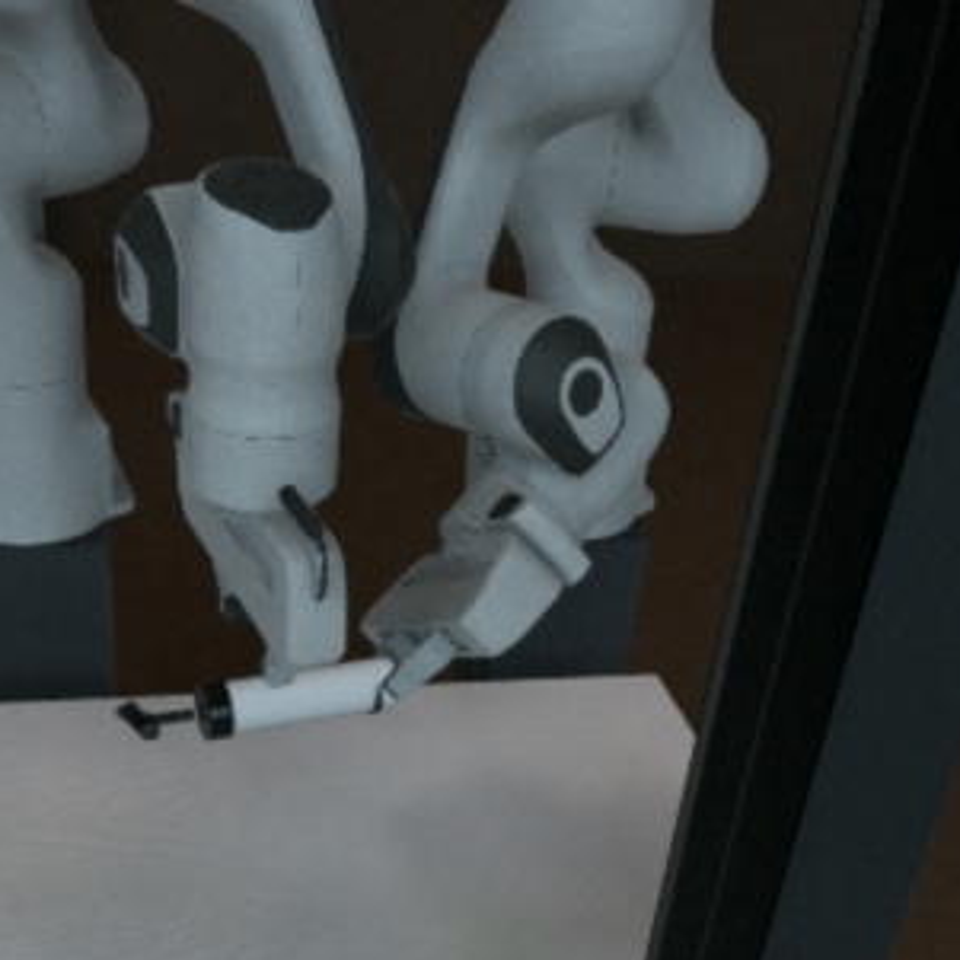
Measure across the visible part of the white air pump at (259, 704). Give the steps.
True size ≈ 16.8 cm
Opposite edges: (127, 723), (382, 687)
Apparent size = √((382 − 127)² + (723 − 687)²) = 258 px
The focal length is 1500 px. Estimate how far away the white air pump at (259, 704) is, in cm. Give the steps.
Depth = focal length × true size / apparent size = 1500 × 16.8 / 258 = 97.7 cm
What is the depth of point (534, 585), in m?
0.95
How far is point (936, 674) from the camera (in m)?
0.49
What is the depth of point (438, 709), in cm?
126.7
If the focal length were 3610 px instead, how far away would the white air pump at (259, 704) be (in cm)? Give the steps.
Depth = focal length × true size / apparent size = 3610 × 16.8 / 258 = 235.1 cm
